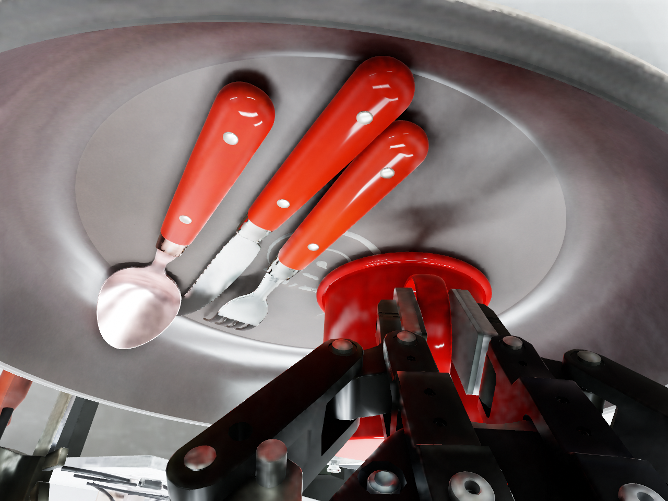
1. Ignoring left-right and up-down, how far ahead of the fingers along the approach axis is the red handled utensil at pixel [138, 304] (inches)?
2.7 in.
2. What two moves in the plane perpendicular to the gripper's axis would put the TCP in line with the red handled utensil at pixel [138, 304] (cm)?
14.9 cm left, 3.1 cm down.
